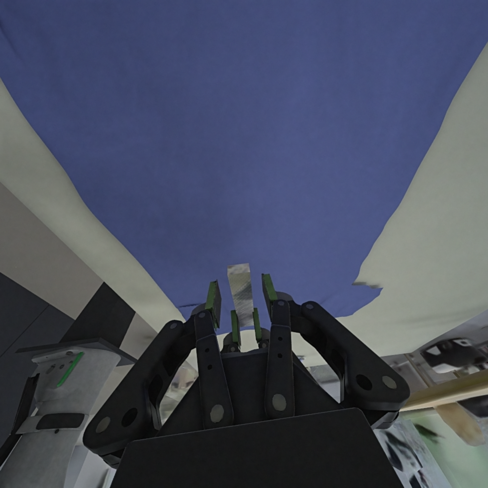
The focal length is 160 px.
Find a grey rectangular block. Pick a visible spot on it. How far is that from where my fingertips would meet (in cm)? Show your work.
Where the fingertips would meet: pixel (240, 286), depth ≈ 16.3 cm
Grey rectangular block: pixel (238, 292), depth ≈ 17.3 cm
Ahead = object depth − fingertip depth = 17.3 − 16.3 = 1.0 cm
Right of the fingertips ≈ -0.2 cm
Down from the fingertips ≈ 1.1 cm
Total distance = √(ahead² + right² + down²) = √(1.0² + (-0.2)² + 1.1²) = 1.5 cm
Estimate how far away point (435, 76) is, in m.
0.17
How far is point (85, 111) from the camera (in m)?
0.16
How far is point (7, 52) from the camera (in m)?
0.13
